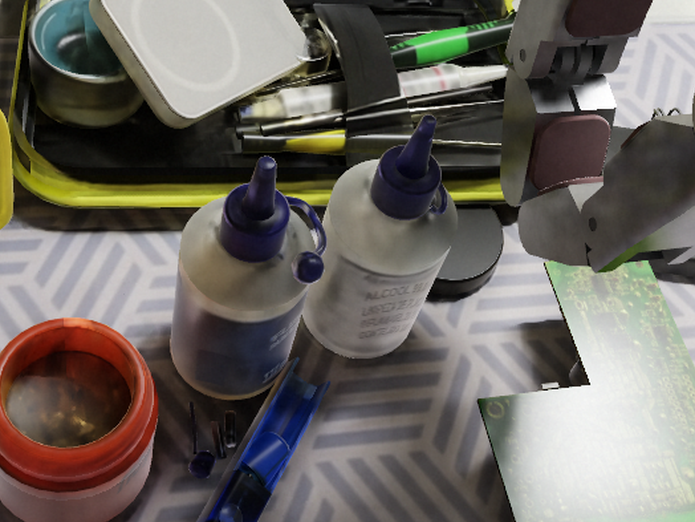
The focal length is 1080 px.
Which sits in front relative to the camera, the white power bank at pixel (222, 37) or the orange pot at pixel (47, 429)?
the orange pot

Relative to the camera, is the surface at (498, 183) nearer than the surface at (577, 411)? Yes or no?
no

camera to the surface at (60, 39) distance pls
Give it in m.
0.506 m

Work out how far the surface at (133, 125) is from the camera's viewpoint. Give it in m.
0.518 m

